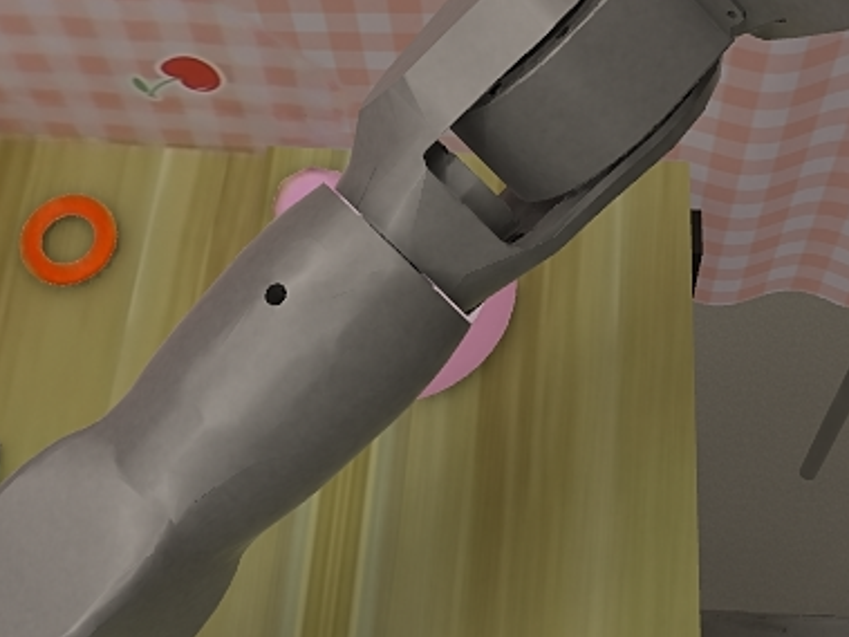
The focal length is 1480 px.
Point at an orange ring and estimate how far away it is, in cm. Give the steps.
Location: (86, 207)
Edges: (20, 239), (115, 239)
Apparent size = 115 − 20 = 95 px
Real size ≈ 7.5 cm
Distance = focal length × real size / apparent size = 1480 × 7.5 / 95 = 116.8 cm
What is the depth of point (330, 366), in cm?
63.7
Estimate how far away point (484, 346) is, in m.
1.026
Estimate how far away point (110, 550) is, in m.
0.653
